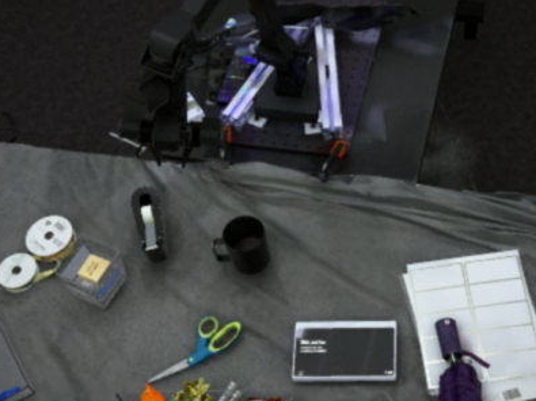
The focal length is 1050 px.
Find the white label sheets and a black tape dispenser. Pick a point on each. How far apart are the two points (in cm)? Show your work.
White label sheets: pixel (481, 306), depth ~ 199.1 cm
Black tape dispenser: pixel (151, 236), depth ~ 211.0 cm
Gap across the image ~ 65.5 cm
Depth gap = 211.0 - 199.1 = 11.9 cm
Total distance = sqrt(gap across the image**2 + depth gap**2) = sqrt(65.5**2 + 11.9**2) = 66.6 cm
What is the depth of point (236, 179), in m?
2.22
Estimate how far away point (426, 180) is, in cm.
305.4
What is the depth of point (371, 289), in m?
2.05
